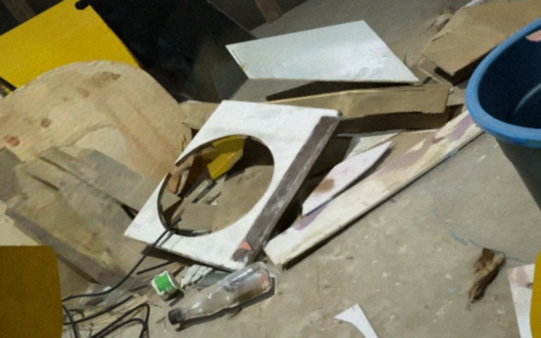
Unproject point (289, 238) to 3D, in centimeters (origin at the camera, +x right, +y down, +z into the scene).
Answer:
(4.0, 14.4, 110.0)

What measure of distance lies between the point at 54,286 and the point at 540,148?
0.526 meters

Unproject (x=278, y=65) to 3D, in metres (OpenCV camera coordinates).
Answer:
(0.024, -0.302, 1.552)

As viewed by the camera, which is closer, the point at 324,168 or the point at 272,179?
the point at 272,179

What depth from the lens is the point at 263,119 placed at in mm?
1422

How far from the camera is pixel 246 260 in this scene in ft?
3.587

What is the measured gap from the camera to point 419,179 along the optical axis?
1.051 m

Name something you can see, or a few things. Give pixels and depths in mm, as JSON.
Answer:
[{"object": "white board", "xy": [243, 238], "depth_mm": 1145}, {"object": "clear bottle", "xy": [259, 284], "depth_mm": 984}, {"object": "brown dry leaf", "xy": [489, 259], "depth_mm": 782}, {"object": "stained plank", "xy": [351, 213], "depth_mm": 1056}]

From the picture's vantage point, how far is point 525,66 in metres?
0.688

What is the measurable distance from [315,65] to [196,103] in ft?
1.648

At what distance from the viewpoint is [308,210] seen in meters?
1.149

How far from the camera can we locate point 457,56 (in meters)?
1.283

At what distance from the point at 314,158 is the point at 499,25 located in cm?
56.3

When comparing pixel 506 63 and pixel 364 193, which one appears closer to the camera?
pixel 506 63

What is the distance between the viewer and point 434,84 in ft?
3.913

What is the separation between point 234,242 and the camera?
3.781ft

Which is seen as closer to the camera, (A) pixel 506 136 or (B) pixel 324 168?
(A) pixel 506 136

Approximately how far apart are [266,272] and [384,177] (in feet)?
1.028
